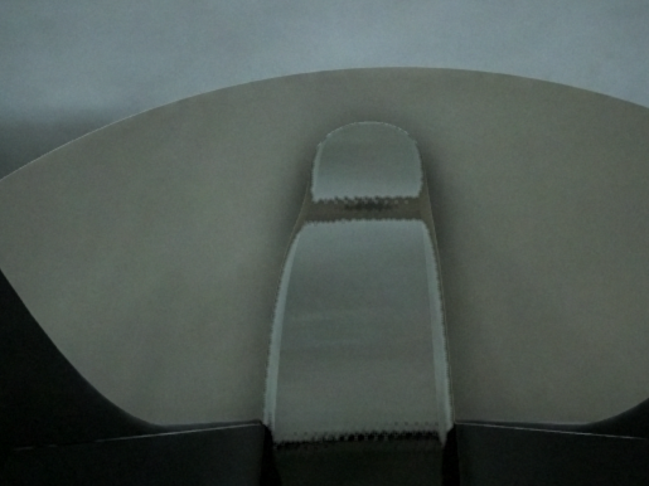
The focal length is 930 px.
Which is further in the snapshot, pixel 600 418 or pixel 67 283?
pixel 67 283

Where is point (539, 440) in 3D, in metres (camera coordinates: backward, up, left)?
(-0.067, -0.014, -0.016)

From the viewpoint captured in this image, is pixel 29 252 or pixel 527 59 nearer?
pixel 29 252

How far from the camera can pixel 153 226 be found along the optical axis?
0.166m

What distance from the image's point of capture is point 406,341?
10.9 cm

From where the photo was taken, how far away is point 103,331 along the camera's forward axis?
15.2cm

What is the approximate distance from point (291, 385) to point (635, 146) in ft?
0.310

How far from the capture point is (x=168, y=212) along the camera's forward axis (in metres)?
0.168

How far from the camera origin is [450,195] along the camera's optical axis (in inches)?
6.50

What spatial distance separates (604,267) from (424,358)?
2.24 inches

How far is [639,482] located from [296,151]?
0.134m

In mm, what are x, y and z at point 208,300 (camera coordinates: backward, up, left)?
(-154, -9, 19)

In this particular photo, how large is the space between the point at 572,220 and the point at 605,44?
0.625ft

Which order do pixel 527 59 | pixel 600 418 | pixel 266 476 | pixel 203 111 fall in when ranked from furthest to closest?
pixel 527 59 → pixel 203 111 → pixel 600 418 → pixel 266 476

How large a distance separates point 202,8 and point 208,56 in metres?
0.019

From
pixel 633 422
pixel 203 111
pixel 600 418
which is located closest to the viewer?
pixel 633 422

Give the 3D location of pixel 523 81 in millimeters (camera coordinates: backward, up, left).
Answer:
(-184, 32, -40)

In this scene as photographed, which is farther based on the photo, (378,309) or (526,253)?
(526,253)

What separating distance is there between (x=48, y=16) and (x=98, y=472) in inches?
11.64

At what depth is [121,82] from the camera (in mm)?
335

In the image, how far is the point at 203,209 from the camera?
0.168 metres

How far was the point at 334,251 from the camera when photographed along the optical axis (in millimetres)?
127

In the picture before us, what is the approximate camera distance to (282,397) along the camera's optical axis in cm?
10.5
